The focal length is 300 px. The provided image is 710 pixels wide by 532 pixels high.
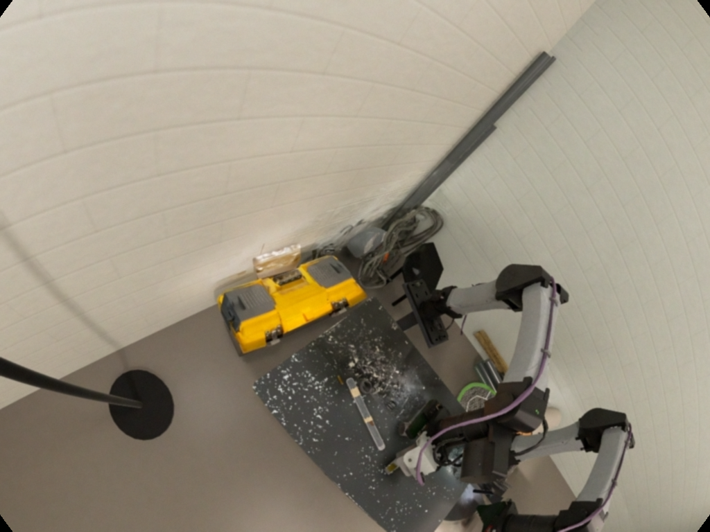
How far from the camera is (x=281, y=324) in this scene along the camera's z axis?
69.6 cm

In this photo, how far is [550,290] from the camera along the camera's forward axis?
433 mm

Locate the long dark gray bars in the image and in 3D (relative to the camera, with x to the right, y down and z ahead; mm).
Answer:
(522,81), at (460, -508, 621)

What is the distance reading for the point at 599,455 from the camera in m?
0.352

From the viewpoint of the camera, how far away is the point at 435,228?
1146 mm

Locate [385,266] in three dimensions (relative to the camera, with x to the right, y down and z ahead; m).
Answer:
(0.126, 0.001, 1.213)

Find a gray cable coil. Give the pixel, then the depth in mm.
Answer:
(375, 258), 891 mm

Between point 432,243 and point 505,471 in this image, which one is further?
point 432,243

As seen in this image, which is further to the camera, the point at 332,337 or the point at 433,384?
the point at 433,384

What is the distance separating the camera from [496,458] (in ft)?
1.078

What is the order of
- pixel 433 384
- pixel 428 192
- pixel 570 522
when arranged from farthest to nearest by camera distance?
pixel 428 192 > pixel 433 384 > pixel 570 522

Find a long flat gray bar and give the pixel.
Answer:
[367,416]

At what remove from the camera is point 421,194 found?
101.0 cm

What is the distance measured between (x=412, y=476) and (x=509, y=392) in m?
0.444

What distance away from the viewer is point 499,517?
1.230ft

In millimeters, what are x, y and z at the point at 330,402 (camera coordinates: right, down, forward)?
(-57, 315, 642)

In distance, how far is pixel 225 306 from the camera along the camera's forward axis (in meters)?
0.674

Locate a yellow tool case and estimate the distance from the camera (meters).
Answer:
(279, 303), 0.710 meters

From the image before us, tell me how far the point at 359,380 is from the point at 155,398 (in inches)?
22.16

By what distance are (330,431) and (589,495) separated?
554 millimetres

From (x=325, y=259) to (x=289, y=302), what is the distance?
19.9cm
